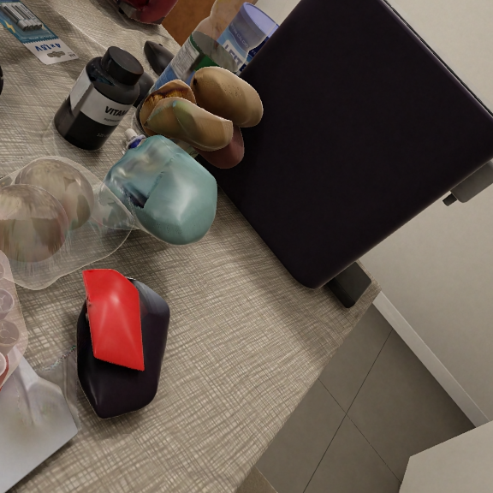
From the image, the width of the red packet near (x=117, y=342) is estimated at 4.5 cm.
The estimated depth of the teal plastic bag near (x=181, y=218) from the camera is 48.7 cm.
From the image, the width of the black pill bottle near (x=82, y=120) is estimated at 6.7 cm.
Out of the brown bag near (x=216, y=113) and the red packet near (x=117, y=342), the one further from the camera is the brown bag.
